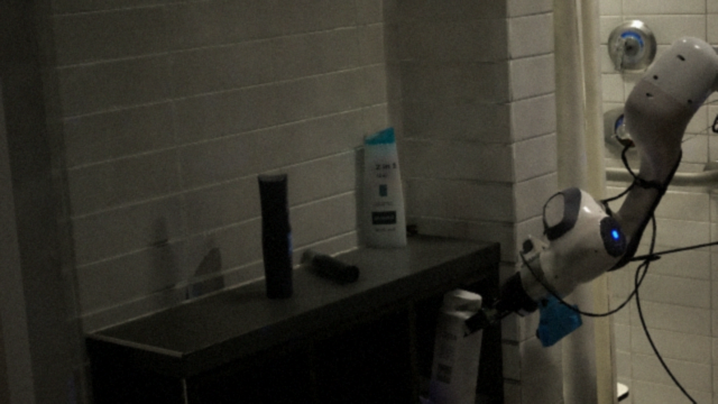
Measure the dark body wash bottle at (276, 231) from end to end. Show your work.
Real size ≈ 19.9 cm
Edges: (273, 174), (280, 298)
Size in the image = √((280 − 273)² + (298 − 174)²) = 124 px
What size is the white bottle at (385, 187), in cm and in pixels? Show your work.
Real size ≈ 22.0 cm
Edges: (385, 129), (385, 248)
Size in the image = 248 − 129 = 119 px
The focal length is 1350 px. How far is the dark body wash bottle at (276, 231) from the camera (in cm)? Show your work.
Depth = focal length × real size / size in the image = 1350 × 19.9 / 124 = 216.7 cm
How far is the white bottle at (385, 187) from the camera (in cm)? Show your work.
Depth = focal length × real size / size in the image = 1350 × 22.0 / 119 = 249.6 cm
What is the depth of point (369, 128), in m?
2.502
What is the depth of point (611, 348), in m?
2.732
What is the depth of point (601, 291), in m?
2.633
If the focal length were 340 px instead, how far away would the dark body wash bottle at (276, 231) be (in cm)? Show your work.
Depth = focal length × real size / size in the image = 340 × 19.9 / 124 = 54.6 cm
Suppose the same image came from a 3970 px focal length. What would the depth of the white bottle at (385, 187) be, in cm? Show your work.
Depth = focal length × real size / size in the image = 3970 × 22.0 / 119 = 733.9 cm
